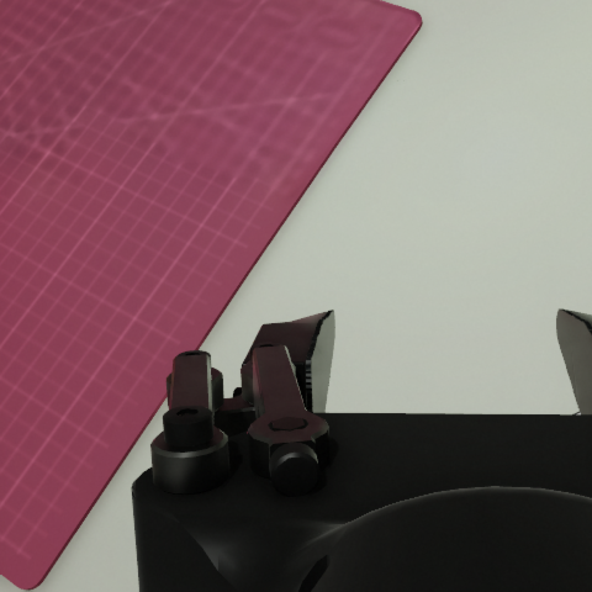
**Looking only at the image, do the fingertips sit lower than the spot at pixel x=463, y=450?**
No.

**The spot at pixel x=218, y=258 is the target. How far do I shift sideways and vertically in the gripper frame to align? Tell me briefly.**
You'd move 91 millimeters left and 21 millimeters down.

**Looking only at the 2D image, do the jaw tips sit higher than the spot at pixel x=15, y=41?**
No.

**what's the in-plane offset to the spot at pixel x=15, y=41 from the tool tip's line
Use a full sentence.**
The in-plane displacement between the gripper axis and the spot at pixel x=15, y=41 amounts to 219 millimeters left and 70 millimeters up.

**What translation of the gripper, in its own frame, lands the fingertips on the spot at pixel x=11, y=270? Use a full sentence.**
The gripper should go 191 millimeters left, 32 millimeters down and 187 millimeters forward.

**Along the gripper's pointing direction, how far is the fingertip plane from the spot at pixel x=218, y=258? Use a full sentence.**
Along where the gripper points, the separation between its tips and the spot at pixel x=218, y=258 is 167 millimeters.

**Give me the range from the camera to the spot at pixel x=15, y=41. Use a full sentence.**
From the viewpoint of this photo, the spot at pixel x=15, y=41 is 498 millimeters away.

